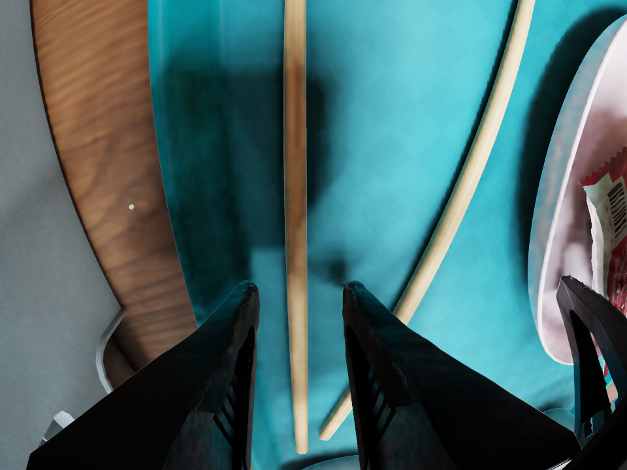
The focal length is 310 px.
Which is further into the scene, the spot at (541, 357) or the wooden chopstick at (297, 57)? spot at (541, 357)
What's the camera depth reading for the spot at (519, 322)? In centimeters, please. 12.8
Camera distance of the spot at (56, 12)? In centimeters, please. 6.3
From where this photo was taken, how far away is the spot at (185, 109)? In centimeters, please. 7.2
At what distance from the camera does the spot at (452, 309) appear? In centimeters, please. 11.9
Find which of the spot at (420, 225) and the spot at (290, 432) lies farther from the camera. spot at (290, 432)
